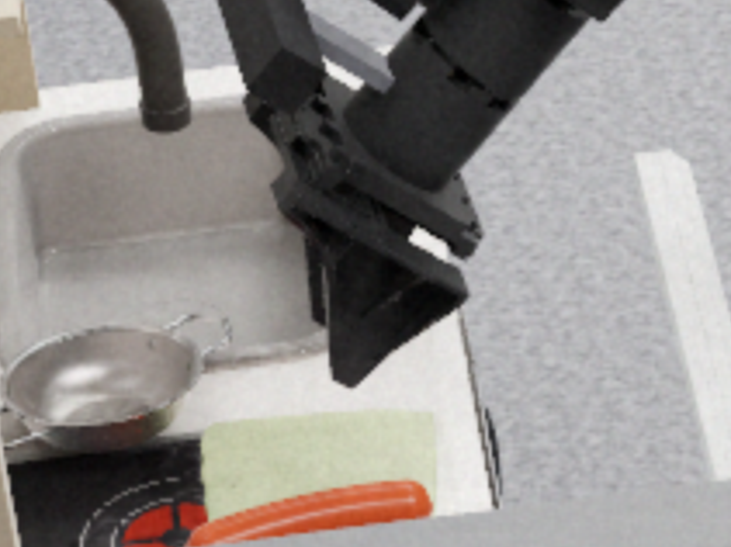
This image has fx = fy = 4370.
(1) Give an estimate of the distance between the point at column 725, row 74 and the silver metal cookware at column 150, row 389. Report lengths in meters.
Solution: 1.45
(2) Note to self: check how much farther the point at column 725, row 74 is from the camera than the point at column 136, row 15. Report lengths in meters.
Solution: 1.35
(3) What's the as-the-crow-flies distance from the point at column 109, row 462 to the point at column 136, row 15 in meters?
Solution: 0.23
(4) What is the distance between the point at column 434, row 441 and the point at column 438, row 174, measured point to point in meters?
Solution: 0.24
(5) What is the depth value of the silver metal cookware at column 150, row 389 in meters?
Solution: 2.14
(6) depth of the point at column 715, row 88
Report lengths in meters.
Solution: 3.50
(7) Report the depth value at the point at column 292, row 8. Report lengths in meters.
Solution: 1.86
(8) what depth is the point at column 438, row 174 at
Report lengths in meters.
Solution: 1.89
